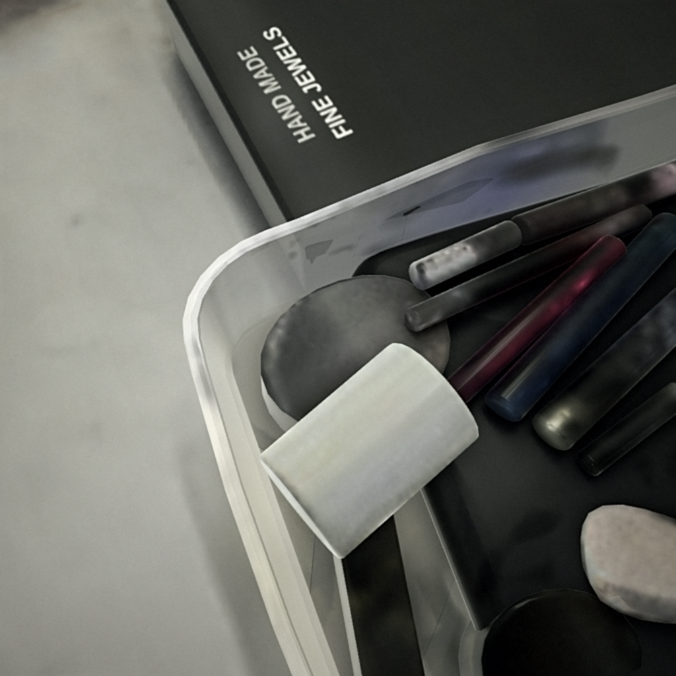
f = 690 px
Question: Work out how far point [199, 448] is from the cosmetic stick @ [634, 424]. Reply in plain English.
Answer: I get 118 millimetres.

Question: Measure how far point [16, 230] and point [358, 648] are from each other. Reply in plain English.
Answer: I get 166 millimetres.

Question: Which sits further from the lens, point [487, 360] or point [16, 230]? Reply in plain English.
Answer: It would be point [16, 230].

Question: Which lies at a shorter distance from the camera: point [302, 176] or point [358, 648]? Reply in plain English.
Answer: Point [358, 648].

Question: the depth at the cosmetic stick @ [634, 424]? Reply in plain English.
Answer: Roughly 173 millimetres.

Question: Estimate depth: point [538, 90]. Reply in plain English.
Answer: About 200 millimetres from the camera.

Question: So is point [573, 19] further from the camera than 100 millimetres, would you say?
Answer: Yes.

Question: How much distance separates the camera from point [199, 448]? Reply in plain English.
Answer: The depth is 198 millimetres.

